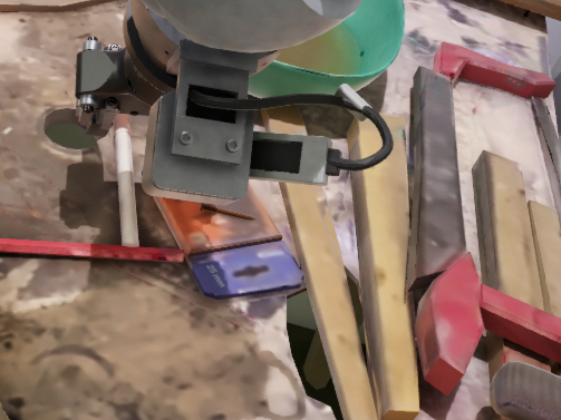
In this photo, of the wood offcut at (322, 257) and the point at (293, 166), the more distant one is the wood offcut at (322, 257).
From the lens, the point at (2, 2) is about 69.8 cm away.
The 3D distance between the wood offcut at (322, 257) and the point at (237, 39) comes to 27.8 cm.
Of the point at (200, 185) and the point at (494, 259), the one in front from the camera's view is the point at (200, 185).
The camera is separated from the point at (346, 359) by 55.5 cm.
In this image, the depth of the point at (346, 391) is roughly 54.0 cm.
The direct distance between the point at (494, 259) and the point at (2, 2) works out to 39.4 cm.
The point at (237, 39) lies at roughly 34.8 cm from the camera.
